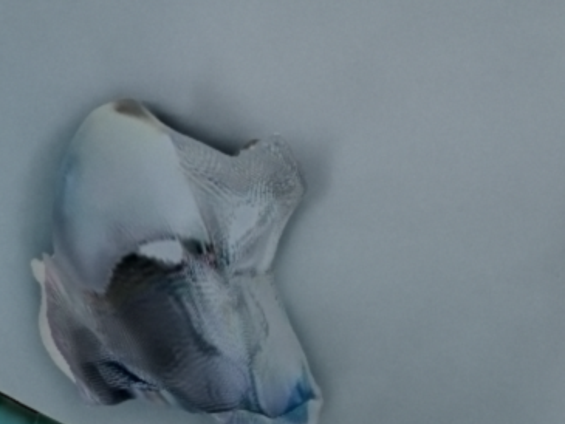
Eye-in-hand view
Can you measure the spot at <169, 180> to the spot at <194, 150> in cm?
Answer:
1.1 centimetres
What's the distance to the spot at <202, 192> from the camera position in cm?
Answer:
16.3 centimetres
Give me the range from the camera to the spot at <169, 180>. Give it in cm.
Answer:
16.3 centimetres
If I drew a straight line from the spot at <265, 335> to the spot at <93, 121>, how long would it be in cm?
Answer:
8.1 centimetres
